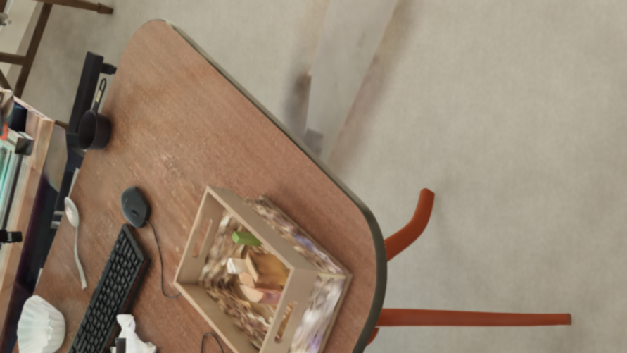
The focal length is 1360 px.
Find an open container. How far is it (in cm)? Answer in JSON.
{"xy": [257, 343], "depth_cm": 225.1}
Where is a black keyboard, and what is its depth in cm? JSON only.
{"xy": [124, 261], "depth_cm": 271.6}
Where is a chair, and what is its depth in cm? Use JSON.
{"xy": [23, 74], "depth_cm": 455.9}
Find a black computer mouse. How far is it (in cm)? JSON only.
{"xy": [130, 198], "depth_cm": 270.3}
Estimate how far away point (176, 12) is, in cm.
417.2
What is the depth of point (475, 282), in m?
3.060
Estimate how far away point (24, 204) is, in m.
3.080
